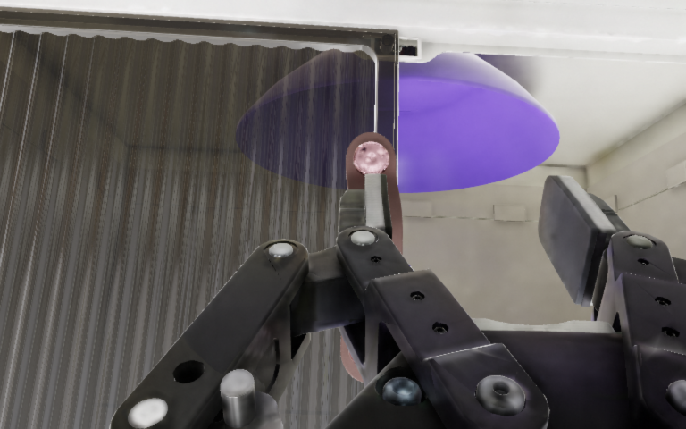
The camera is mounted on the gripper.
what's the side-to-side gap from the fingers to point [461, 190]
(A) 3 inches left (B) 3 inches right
B
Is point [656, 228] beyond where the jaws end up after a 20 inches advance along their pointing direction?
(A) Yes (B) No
B
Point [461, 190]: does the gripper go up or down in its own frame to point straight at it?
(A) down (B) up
A
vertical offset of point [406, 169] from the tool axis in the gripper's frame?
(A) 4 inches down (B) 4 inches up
A
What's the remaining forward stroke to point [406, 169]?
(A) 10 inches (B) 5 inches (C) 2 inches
A
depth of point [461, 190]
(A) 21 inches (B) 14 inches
A
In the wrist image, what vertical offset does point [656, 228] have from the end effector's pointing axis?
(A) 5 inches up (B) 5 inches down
B
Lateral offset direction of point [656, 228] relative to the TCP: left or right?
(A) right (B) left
A
